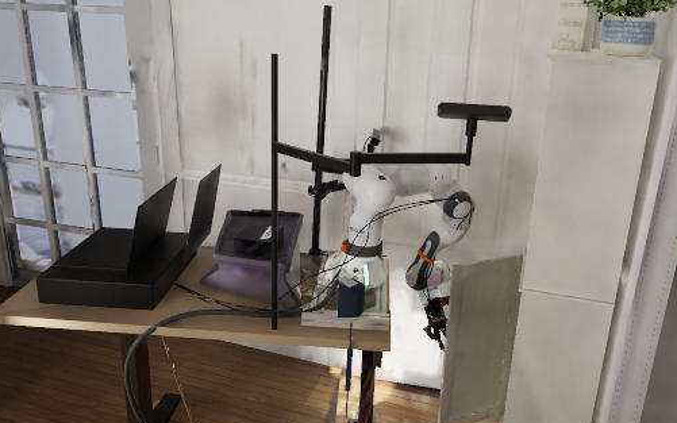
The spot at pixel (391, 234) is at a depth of 8.5 ft.
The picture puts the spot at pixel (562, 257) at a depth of 6.2 ft.
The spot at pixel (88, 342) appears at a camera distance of 10.0 ft.
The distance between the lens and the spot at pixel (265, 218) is 7.2 ft.
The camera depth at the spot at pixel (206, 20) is 8.7 ft.
